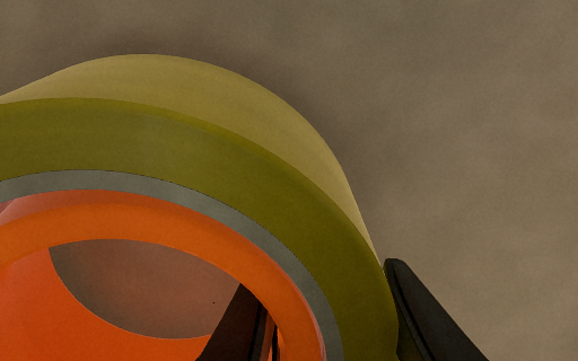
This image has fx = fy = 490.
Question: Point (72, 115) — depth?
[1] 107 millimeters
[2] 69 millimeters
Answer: 2

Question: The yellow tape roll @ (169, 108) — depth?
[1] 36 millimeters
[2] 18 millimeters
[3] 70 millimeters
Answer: 3

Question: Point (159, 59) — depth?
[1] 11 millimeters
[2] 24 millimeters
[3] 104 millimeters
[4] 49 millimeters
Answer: 3

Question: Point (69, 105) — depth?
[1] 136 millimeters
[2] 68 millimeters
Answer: 2

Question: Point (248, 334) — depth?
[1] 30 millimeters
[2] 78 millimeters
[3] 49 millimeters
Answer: 2

